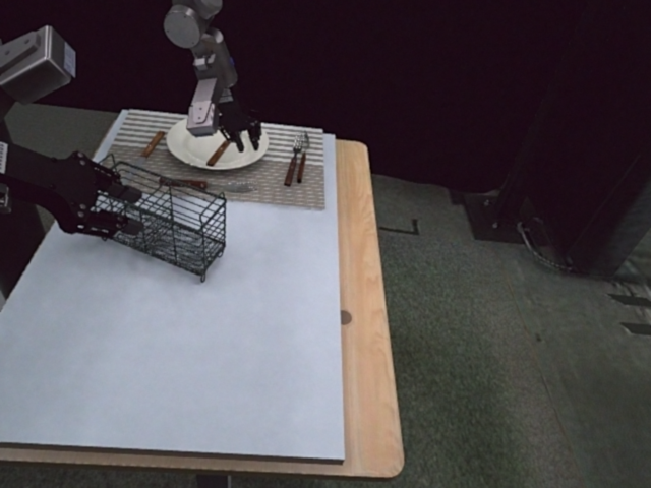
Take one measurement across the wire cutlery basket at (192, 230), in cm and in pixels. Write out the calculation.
Real span ≈ 13.2 cm
Edges: (144, 254), (171, 177)
Span in pixels = √((171 − 144)² + (254 − 177)²) = 82 px
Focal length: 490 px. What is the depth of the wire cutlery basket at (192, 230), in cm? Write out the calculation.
Distance from the camera = focal length × real span / span in pixels = 490 × 13.2 / 82 = 78.9 cm
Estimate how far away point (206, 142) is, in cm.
109.6
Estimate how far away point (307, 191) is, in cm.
102.1
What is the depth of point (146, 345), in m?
0.717
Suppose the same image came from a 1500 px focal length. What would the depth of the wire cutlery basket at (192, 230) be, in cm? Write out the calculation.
Distance from the camera = focal length × real span / span in pixels = 1500 × 13.2 / 82 = 241.5 cm
